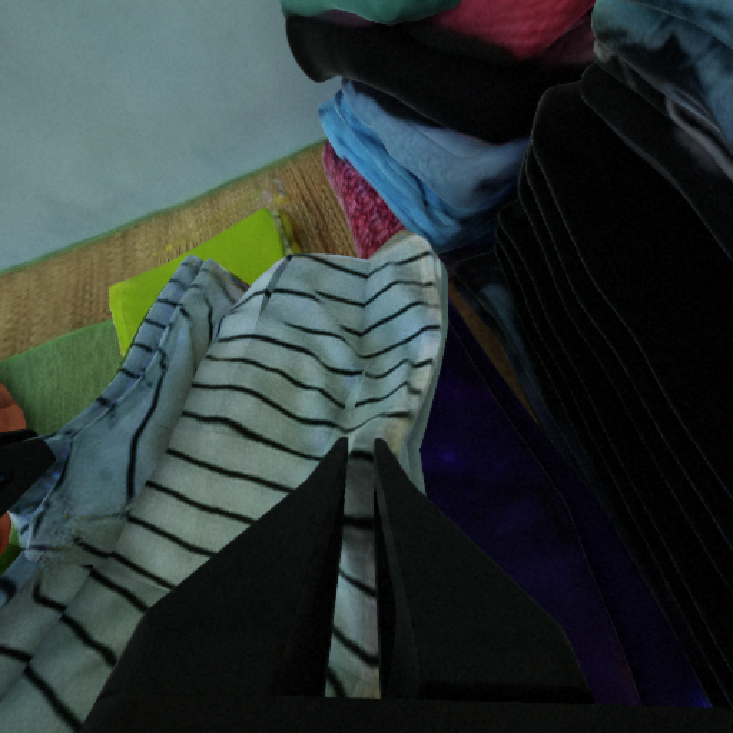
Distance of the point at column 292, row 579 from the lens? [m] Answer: 0.047m, roughly.
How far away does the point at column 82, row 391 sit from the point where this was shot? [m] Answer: 0.460m or so.
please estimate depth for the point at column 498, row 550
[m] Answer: Looks like 0.197m.
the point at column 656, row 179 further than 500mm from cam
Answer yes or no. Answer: no
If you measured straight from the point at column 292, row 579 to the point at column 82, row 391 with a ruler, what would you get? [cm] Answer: Best guess: 56.6cm.
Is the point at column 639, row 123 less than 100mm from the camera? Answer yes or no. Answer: no
